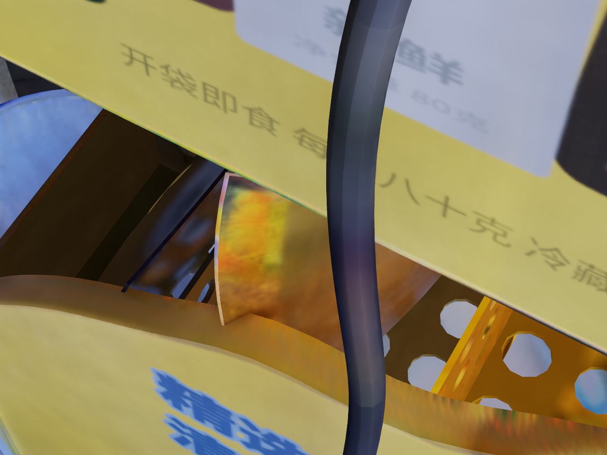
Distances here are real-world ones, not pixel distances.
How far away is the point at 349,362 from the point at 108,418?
0.857 feet

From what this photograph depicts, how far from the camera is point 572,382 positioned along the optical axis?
1.571 feet

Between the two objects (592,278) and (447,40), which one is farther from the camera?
(592,278)

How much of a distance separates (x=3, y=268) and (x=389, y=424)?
10.66 inches

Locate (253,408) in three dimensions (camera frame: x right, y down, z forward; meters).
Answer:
(-0.014, 0.051, 0.378)

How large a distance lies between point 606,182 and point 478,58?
0.03 meters

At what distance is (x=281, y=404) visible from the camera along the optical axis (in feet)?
1.19

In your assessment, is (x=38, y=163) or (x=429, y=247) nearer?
(x=429, y=247)

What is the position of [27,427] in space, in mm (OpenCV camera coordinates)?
(-113, 82, 544)

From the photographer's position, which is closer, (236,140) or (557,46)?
(557,46)

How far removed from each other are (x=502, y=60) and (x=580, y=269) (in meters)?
0.05

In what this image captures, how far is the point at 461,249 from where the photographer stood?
9.69 inches

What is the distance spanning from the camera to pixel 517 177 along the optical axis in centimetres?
21.8

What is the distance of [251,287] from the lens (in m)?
0.35

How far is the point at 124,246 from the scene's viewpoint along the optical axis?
1.569 ft

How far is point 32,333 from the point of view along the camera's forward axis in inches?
17.11

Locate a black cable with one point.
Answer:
(359,50)

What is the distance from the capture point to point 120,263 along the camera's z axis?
1.485 ft
